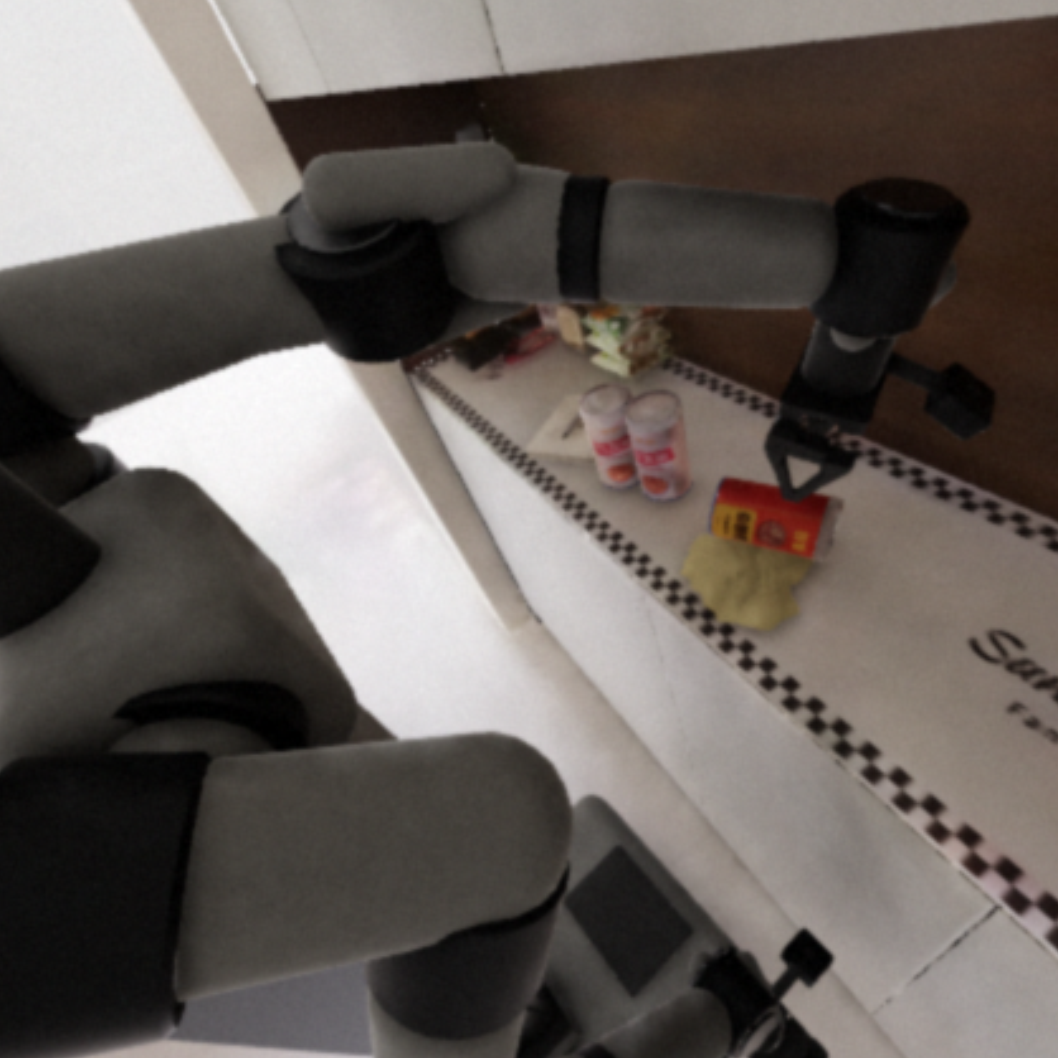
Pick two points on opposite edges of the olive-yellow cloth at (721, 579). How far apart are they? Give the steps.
Actual span ≈ 11.9 cm
Edge pixels: (680, 570), (791, 596)
Span in pixels = √((791 − 680)² + (596 − 570)²) = 114 px
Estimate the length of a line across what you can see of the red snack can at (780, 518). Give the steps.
Actual span ≈ 10.6 cm
Edge pixels: (711, 503), (819, 527)
Span in pixels = √((819 − 711)² + (527 − 503)²) = 111 px
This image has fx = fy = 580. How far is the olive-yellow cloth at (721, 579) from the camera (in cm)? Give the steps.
Depth = focal length × actual span ÷ span in pixels = 580 × 11.9 ÷ 114 = 60.5 cm
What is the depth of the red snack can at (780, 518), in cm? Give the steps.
Depth = focal length × actual span ÷ span in pixels = 580 × 10.6 ÷ 111 = 55.4 cm
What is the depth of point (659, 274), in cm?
31.0
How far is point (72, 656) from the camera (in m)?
0.231
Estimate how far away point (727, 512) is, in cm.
58.9
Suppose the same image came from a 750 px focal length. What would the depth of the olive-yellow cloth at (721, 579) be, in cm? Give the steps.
Depth = focal length × actual span ÷ span in pixels = 750 × 11.9 ÷ 114 = 78.3 cm
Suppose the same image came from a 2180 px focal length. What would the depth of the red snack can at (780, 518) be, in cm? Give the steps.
Depth = focal length × actual span ÷ span in pixels = 2180 × 10.6 ÷ 111 = 208.2 cm
